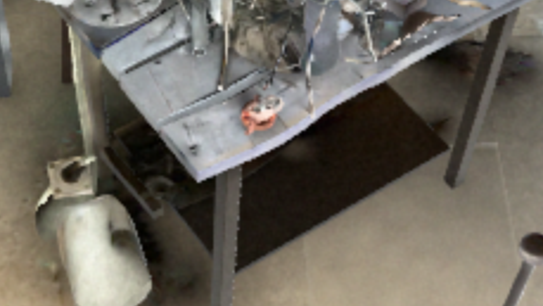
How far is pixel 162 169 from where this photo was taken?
3.23 meters

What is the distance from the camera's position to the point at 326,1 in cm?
247.6

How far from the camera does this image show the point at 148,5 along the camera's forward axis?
273.4cm

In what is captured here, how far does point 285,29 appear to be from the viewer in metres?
2.67

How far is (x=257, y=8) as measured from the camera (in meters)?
2.76

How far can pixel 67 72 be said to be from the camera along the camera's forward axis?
3593mm

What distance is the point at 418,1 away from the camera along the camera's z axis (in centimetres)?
277.7

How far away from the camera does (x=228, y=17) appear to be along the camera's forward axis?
2.75 meters

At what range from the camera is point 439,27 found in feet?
9.11
